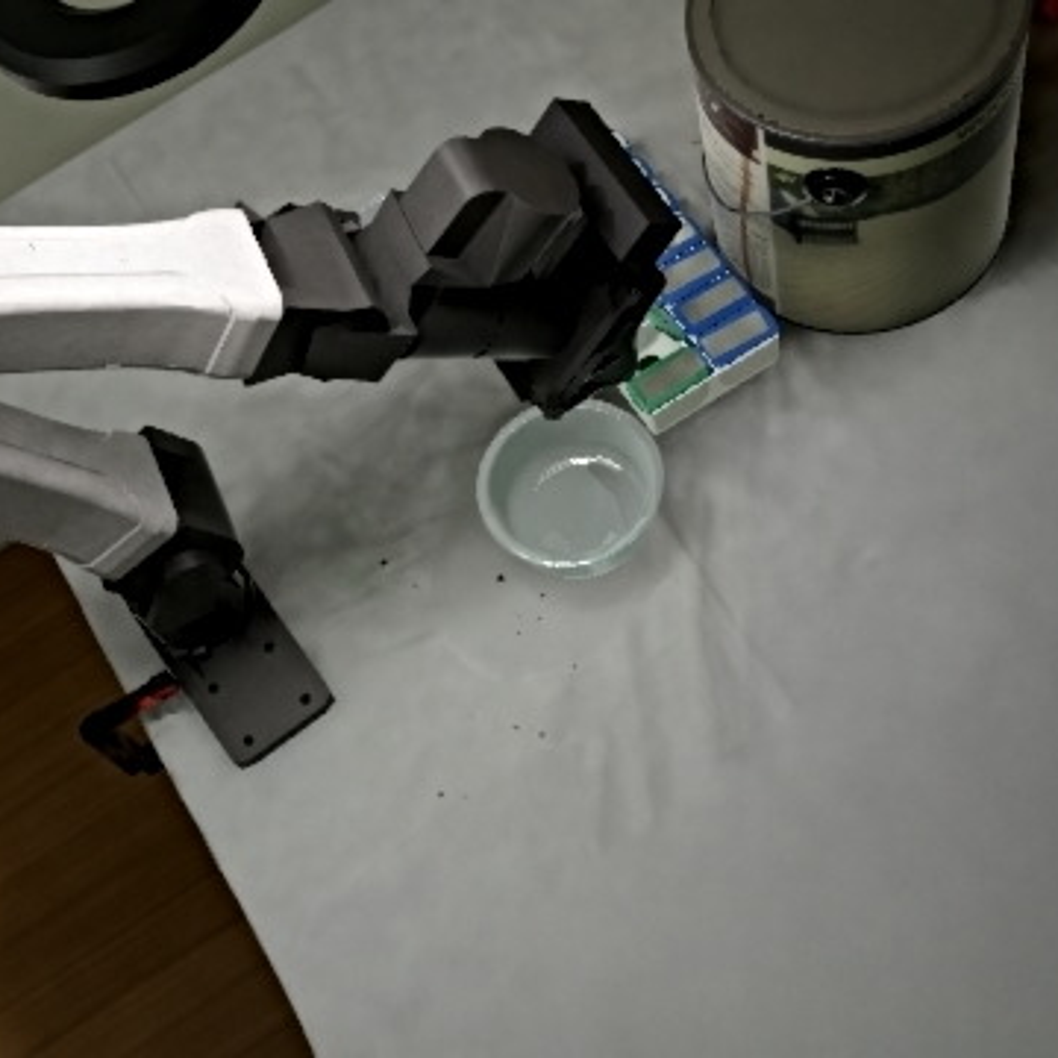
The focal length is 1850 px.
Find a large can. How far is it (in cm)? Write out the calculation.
Pixel: (889, 236)
Endpoints: (702, 167), (1013, 167)
Size in pixels = 1013 - 702 = 311 px
Physical size ≈ 16.3 cm
Distance = focal length · physical size / size in pixels = 1850 · 16.3 / 311 = 97.0 cm
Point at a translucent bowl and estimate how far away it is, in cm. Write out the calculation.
Pixel: (603, 454)
Endpoints: (491, 444), (652, 525)
Size in pixels = √((652 - 491)² + (525 - 444)²) = 180 px
Physical size ≈ 10.5 cm
Distance = focal length · physical size / size in pixels = 1850 · 10.5 / 180 = 107.9 cm
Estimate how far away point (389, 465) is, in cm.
111.8
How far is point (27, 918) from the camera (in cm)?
186.1
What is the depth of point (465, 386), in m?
1.127
